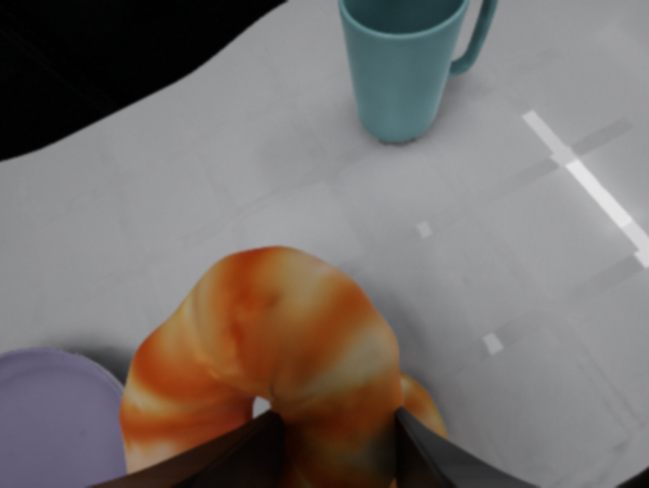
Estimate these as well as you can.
| the teal mug seen at 402,70 distance along gripper axis | 4.7 in |
| the teal mug seen at 402,70 left/right from fingers | right: 1.4 in |
